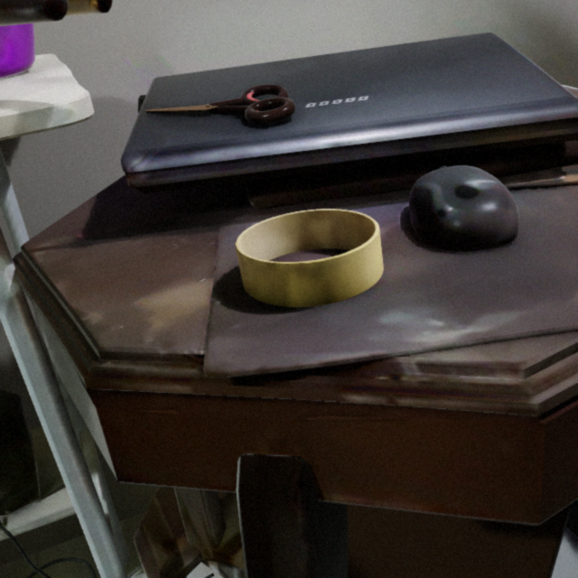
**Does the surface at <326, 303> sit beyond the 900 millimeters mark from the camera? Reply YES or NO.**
NO

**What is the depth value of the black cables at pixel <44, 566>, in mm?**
862 millimeters

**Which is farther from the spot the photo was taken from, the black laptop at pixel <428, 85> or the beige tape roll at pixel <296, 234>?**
the black laptop

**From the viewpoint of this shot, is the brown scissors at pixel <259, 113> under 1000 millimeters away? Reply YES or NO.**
YES

